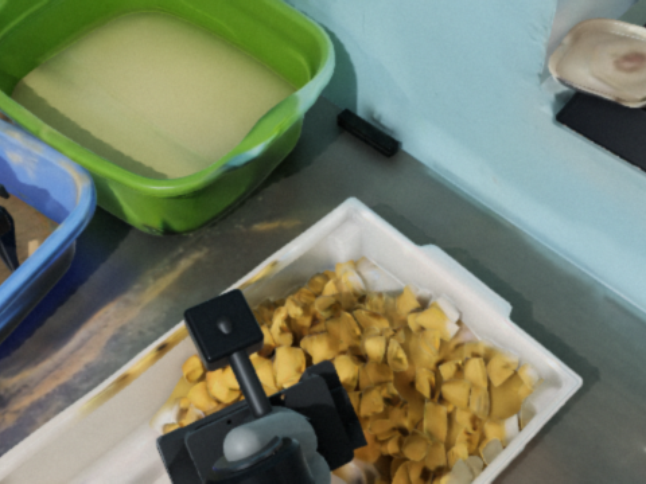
| the raw dumpling at 438,428 distance from the white tray at 477,305 | 12.6 cm |
| real distance the small black block at 389,143 to the spot at 641,375 | 39.1 cm |
| depth at the white tray at 477,305 | 88.7 cm |
| farther of the small black block at 389,143 and the raw dumpling at 438,428 | the small black block |
| the spot at 51,206 observed depth | 102.9 cm |
